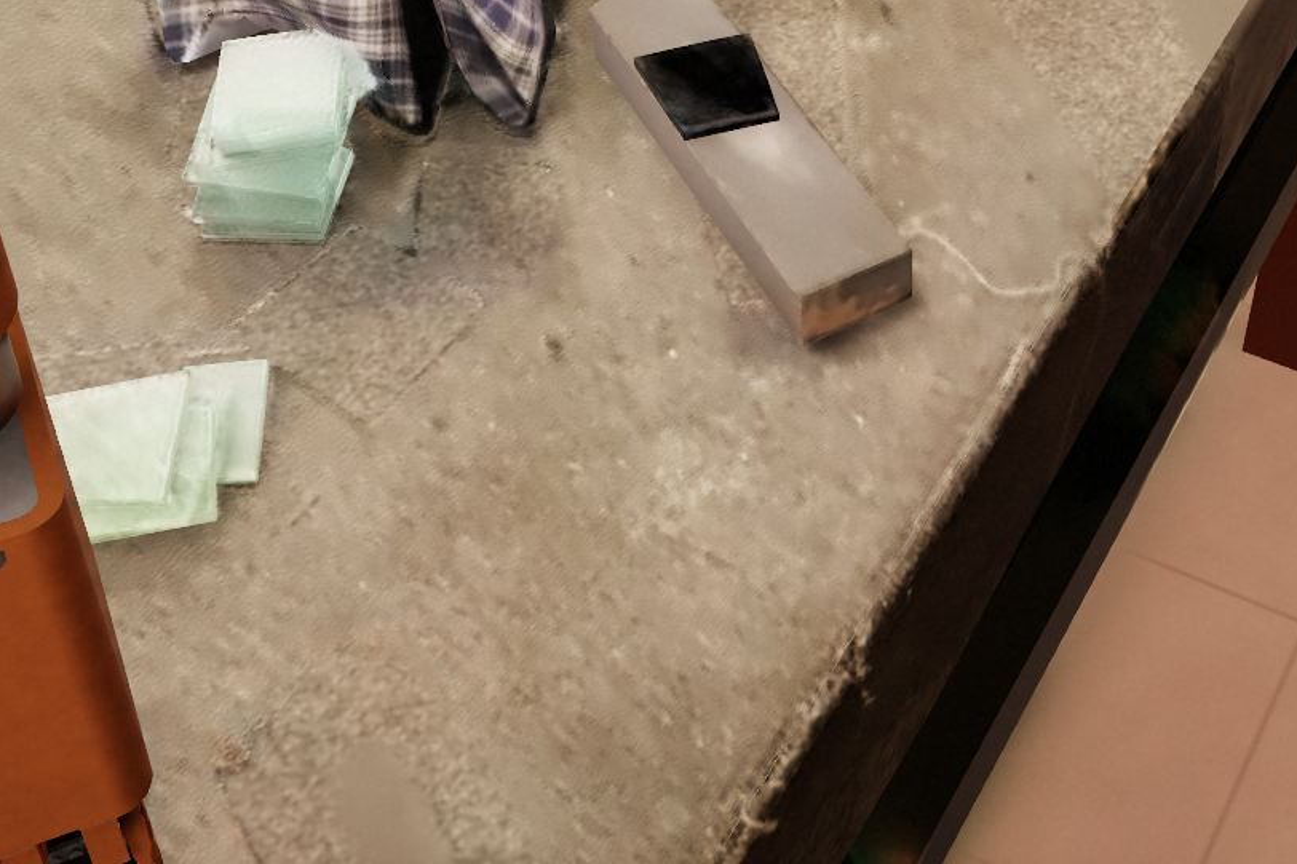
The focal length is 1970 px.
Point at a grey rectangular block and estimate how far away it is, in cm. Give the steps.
Position in the image: (764, 186)
Endpoints: (693, 193), (804, 113)
Apparent size = √((804 - 693)² + (193 - 113)²) = 137 px
True size ≈ 5.4 cm
Distance from the camera = focal length × true size / apparent size = 1970 × 5.4 / 137 = 77.6 cm
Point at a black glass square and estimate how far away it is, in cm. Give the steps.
Position in the image: (714, 75)
Endpoints: (656, 99), (766, 75)
Apparent size = √((766 - 656)² + (99 - 75)²) = 113 px
True size ≈ 4.5 cm
Distance from the camera = focal length × true size / apparent size = 1970 × 4.5 / 113 = 78.5 cm
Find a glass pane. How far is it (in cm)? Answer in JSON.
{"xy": [194, 497], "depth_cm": 67.1}
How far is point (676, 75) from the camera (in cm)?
78.5
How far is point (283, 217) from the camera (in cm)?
76.2
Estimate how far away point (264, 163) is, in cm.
77.7
